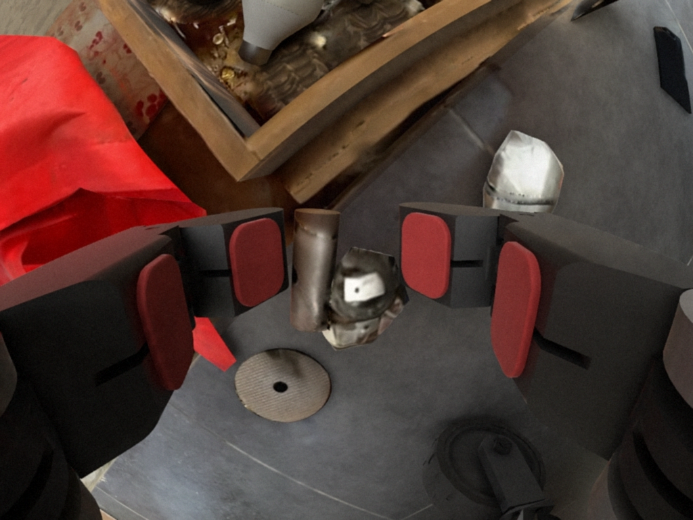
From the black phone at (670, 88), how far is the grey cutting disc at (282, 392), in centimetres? around 59.2 cm
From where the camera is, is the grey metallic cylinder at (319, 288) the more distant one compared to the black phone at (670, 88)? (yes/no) no
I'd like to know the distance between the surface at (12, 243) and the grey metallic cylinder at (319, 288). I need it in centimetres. around 23.8 cm
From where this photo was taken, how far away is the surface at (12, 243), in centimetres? around 14.8 cm
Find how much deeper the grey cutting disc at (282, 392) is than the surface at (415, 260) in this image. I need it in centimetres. around 17.2 cm
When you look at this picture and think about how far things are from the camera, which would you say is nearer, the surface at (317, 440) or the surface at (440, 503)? the surface at (440, 503)
